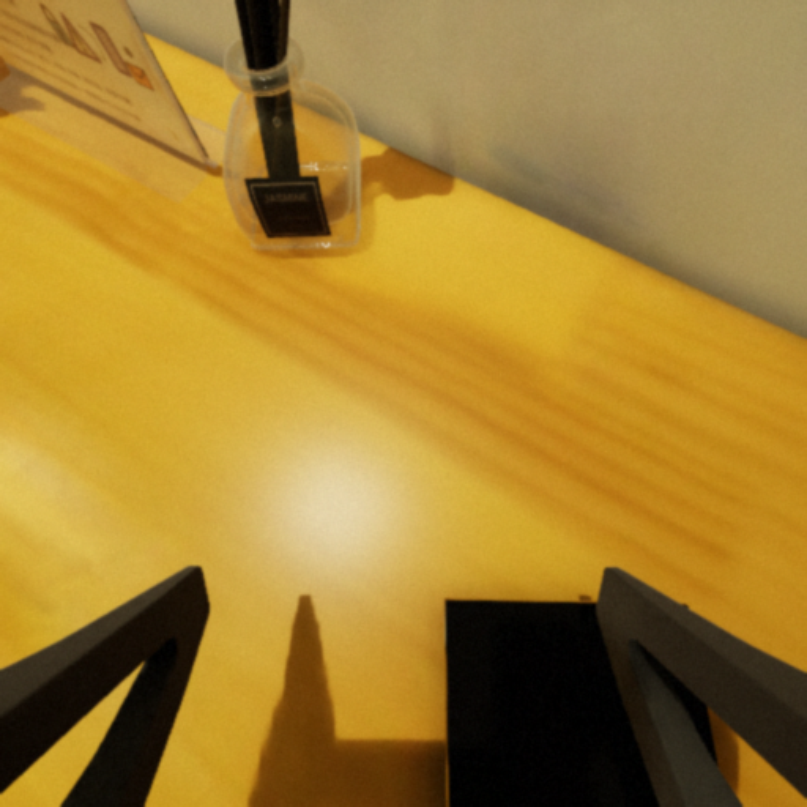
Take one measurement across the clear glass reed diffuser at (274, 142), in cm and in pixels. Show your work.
Real size ~ 5.4 cm
Edges: (225, 142), (358, 142)
Size in the image = 358 - 225 = 133 px
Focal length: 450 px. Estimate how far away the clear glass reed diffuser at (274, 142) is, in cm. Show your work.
Depth = focal length * real size / size in the image = 450 * 5.4 / 133 = 18.3 cm
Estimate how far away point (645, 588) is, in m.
0.09
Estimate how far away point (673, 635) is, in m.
0.08
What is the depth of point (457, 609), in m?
0.15
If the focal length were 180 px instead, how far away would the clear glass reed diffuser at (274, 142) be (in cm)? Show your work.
Depth = focal length * real size / size in the image = 180 * 5.4 / 133 = 7.3 cm
